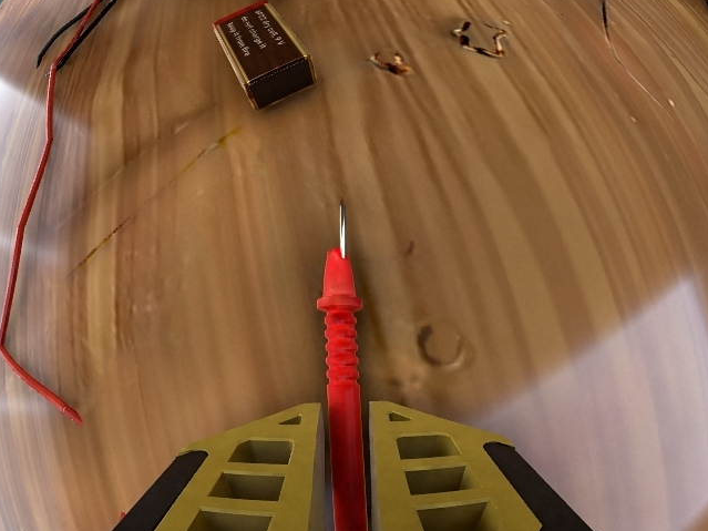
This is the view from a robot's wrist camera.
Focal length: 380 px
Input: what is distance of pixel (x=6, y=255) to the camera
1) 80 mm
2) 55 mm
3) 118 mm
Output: 3
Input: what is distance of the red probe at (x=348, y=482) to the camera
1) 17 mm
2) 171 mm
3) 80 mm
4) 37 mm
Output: 3
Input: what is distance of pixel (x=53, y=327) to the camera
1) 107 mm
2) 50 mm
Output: 1
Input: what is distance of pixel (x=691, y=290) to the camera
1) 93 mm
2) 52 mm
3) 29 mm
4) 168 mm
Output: 1
